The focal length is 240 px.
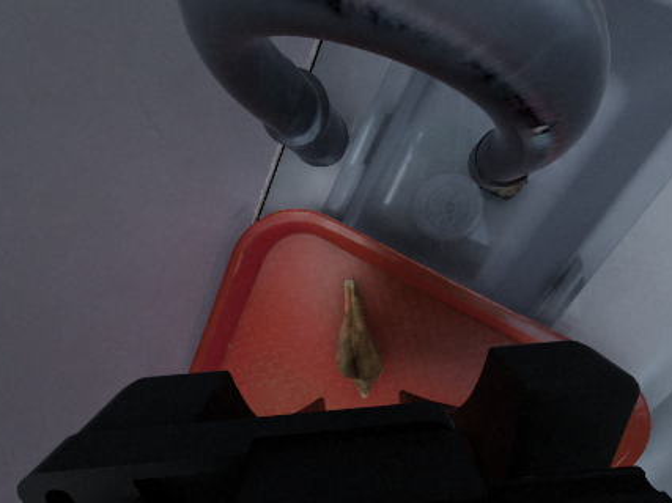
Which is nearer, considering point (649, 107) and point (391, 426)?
point (391, 426)

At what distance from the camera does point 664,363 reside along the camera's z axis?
0.138 metres

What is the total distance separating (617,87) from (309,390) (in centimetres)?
33.6

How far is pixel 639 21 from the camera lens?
0.125 meters

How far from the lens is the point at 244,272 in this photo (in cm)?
19.0

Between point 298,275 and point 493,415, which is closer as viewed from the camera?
point 493,415

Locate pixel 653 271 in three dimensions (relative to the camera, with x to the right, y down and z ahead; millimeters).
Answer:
(201, 12, 132)

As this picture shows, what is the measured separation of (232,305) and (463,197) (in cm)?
22.0

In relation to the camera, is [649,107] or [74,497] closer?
[74,497]

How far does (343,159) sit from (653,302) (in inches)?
8.81

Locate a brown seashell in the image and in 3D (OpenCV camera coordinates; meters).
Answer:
(365, 356), at (0.022, 0.070, 0.158)

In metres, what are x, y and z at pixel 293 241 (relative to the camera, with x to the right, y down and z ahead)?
(-0.030, -0.008, 0.185)

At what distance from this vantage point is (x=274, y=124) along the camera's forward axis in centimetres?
12.0

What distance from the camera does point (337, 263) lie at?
17.9 cm

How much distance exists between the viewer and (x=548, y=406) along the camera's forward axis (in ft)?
0.121

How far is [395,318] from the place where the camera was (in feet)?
0.570

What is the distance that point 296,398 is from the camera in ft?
0.680

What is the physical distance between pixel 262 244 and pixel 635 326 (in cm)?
26.1
